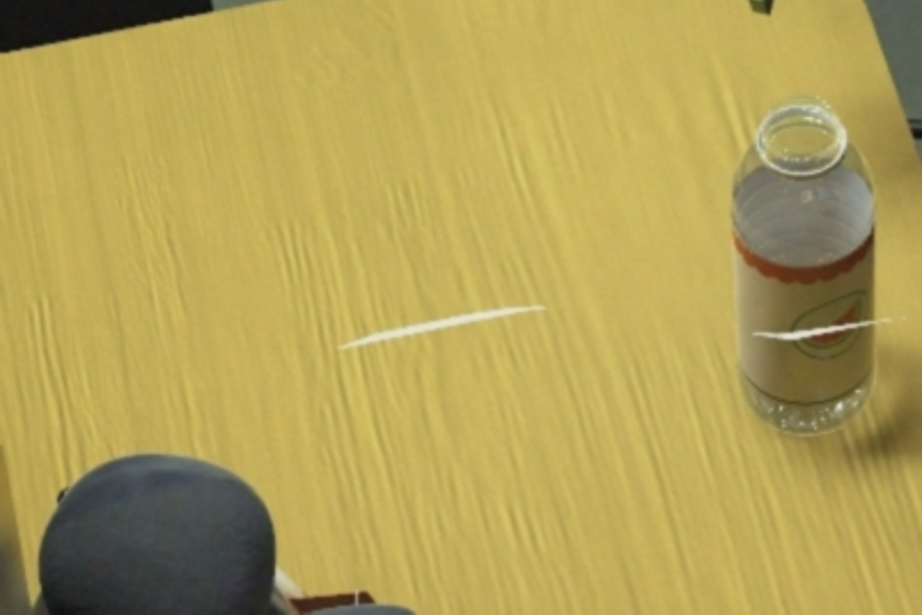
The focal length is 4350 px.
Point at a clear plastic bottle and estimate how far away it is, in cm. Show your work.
Pixel: (790, 226)
Edges: (734, 265), (873, 265)
Size in the image = 873 − 734 = 139 px
True size ≈ 6.4 cm
Distance = focal length × true size ÷ size in the image = 4350 × 6.4 ÷ 139 = 200.3 cm
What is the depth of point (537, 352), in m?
2.099
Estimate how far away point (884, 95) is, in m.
2.199
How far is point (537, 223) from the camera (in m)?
2.150
